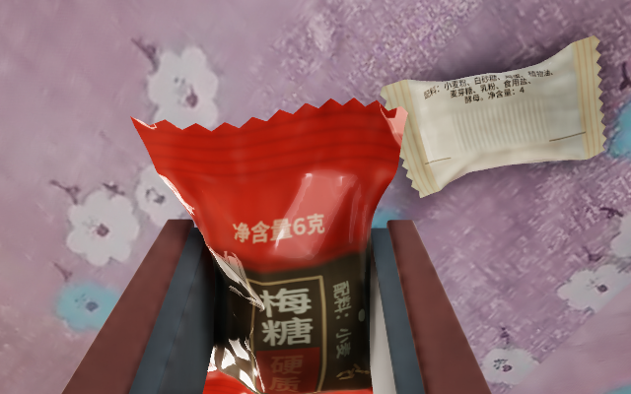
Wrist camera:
Q1. What distance separates the red brown candy packet at pixel (325,165) from the camera?
A: 17 centimeters
B: 8 centimeters
C: 2 centimeters
D: 4 centimeters
A1. B

Q2. Tell me if the small white packet at pixel (490,127) is nearer to the camera than 8 centimeters.
A: Yes
B: No
A2. B

Q3. What's the z-distance of the spot at pixel (349,229) from the camera?
A: 8 centimeters
B: 15 centimeters
A3. A

Q4. Please tell me the depth of the spot at pixel (256,226) as seen from the camera.
A: 5 centimeters
B: 8 centimeters
A4. B

Q5. What's the as-the-crow-flies distance from the small white packet at pixel (490,127) to the red brown candy packet at pixel (325,165)?
A: 8 centimeters
B: 16 centimeters
A5. A

Q6. Range to the spot at pixel (361,356)?
A: 5 centimeters
B: 6 centimeters
C: 9 centimeters
D: 3 centimeters
A6. C

Q7. I need to know if the spot at pixel (291,165) is closer than 10 centimeters to the camera.
A: Yes
B: No
A7. A

